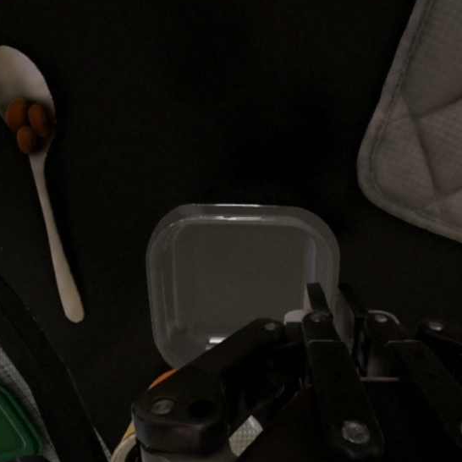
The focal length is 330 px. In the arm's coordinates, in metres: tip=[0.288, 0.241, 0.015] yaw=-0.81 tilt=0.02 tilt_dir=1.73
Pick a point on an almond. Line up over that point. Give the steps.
Almond: pixel (15, 107)
Where the gripper would land: (310, 261)
Gap right in the picture ≈ -0.179 m
Gap up in the picture ≈ 0.093 m
Picture right, in the arm's axes = (cos(yaw), sin(yaw)) = (cos(-0.81), sin(-0.81)) = (0.689, -0.724)
Picture up, in the arm's axes = (-sin(yaw), cos(yaw)) = (0.724, 0.689)
Move = gap right × picture right + gap up × picture up = -0.179 × (0.689, -0.724) + 0.093 × (0.724, 0.689) = (-0.056, 0.194) m
Goal = tip + move = (0.288, 0.241) + (-0.056, 0.194) = (0.232, 0.435) m
Length of the move = √((-0.056)² + 0.194²) = 0.202 m
Already lined up (within 0.02 m)? 0.202 ≥ 0.02, so no
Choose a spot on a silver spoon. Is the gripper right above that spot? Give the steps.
Silver spoon: pixel (5, 81)
Where the gripper would land: (310, 261)
Gap right in the picture ≈ -0.184 m
Gap up in the picture ≈ 0.107 m
Picture right, in the arm's axes = (cos(yaw), sin(yaw)) = (cos(-0.81), sin(-0.81)) = (0.689, -0.724)
Picture up, in the arm's axes = (-sin(yaw), cos(yaw)) = (0.724, 0.689)
Move = gap right × picture right + gap up × picture up = -0.184 × (0.689, -0.724) + 0.107 × (0.724, 0.689) = (-0.049, 0.207) m
Goal = tip + move = (0.288, 0.241) + (-0.049, 0.207) = (0.239, 0.448) m
Length of the move = √((-0.049)² + 0.207²) = 0.213 m
Lined up (within 0.02 m)? 0.213 ≥ 0.02, so no
